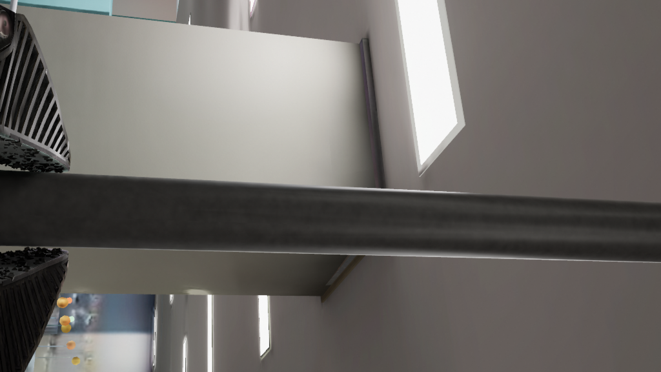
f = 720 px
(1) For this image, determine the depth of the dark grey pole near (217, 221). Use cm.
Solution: Estimated at 17.7 centimeters.
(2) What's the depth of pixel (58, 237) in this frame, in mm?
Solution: Around 171 millimeters.
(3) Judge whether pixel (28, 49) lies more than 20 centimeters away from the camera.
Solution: nope
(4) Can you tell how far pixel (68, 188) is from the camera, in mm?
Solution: It's about 171 millimeters away.
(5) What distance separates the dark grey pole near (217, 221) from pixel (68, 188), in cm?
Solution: roughly 3.6 centimeters
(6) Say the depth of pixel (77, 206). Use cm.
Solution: About 17.0 centimeters.
